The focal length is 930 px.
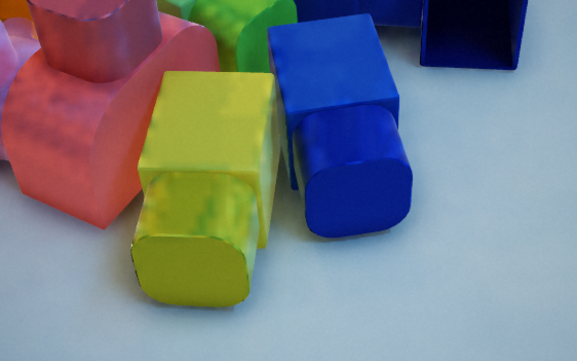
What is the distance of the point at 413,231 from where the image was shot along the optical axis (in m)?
0.25

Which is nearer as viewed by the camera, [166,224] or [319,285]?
[166,224]

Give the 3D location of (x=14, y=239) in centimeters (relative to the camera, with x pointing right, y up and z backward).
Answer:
(-7.6, -1.6, -26.0)

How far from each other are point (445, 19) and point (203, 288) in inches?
5.41

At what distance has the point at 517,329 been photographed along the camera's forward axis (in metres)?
0.23

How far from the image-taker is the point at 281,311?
0.24m

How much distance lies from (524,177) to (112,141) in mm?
116

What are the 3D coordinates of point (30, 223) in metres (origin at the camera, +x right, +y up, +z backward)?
(-0.073, -0.012, -0.264)

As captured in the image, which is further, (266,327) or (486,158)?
(486,158)

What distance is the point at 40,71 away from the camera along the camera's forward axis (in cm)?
25.1

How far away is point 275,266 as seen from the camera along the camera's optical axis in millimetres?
248

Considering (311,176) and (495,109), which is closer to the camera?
(311,176)

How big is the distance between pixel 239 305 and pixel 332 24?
0.282 ft

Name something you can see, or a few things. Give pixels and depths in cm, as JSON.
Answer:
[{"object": "blue block", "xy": [345, 139], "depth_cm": 23.7}, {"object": "yellow block", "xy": [216, 241], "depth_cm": 21.8}]

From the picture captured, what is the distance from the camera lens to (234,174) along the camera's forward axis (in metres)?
0.23

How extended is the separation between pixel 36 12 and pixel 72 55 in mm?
14

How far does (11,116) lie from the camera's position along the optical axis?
251 millimetres

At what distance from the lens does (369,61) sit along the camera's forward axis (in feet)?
0.84
